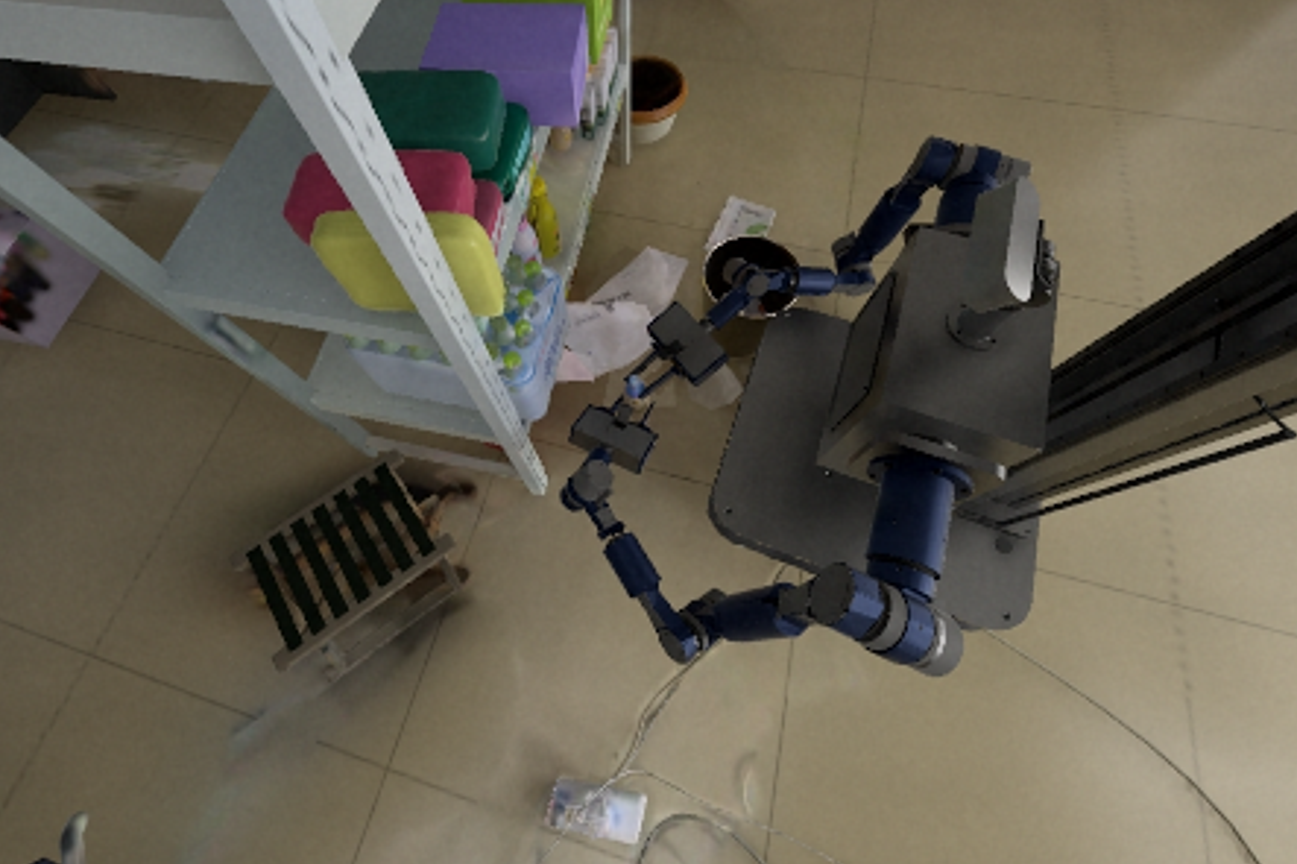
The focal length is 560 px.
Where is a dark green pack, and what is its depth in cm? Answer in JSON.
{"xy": [507, 177], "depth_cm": 80.9}
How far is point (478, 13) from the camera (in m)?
0.876
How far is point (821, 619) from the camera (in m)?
0.635
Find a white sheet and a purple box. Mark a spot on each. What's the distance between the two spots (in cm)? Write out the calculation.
White sheet: pixel (651, 279), depth ~ 167.9 cm
Purple box: pixel (525, 68), depth ~ 81.9 cm
Difference in the image plane ~ 31.7 cm
Depth difference = 167.9 - 81.9 = 86.0 cm
Straight-line distance = sqrt(difference in the image plane**2 + depth difference**2) = sqrt(31.7**2 + 86.0**2) = 91.7 cm
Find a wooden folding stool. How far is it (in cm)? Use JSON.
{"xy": [311, 625], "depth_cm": 106.9}
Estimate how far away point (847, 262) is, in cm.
120.0
